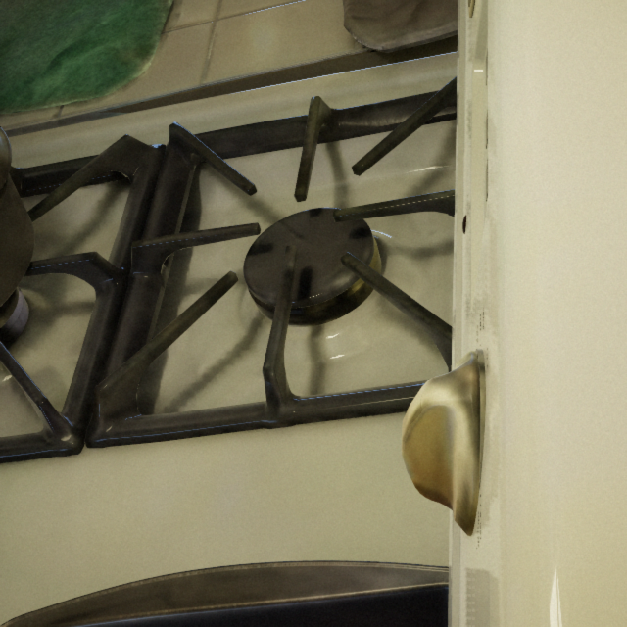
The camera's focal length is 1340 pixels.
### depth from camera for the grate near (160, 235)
Its depth is about 833mm.

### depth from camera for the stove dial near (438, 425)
Its depth is about 385mm.

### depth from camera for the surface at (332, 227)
Its depth is about 793mm.

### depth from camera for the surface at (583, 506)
Its depth is about 278mm.

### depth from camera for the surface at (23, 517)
Its depth is about 705mm.

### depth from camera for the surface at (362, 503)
Its depth is about 645mm.

